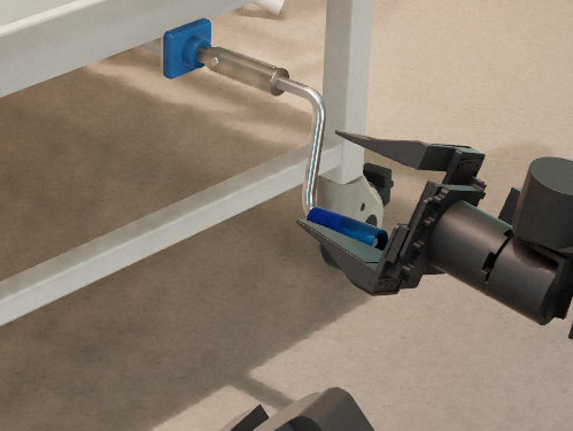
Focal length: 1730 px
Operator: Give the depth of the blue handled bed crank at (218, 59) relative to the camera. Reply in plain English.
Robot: The blue handled bed crank at (218, 59) sits about 1.49m away.
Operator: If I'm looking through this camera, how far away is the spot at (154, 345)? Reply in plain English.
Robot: Depth: 1.87m.
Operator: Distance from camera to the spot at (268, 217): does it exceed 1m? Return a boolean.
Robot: true
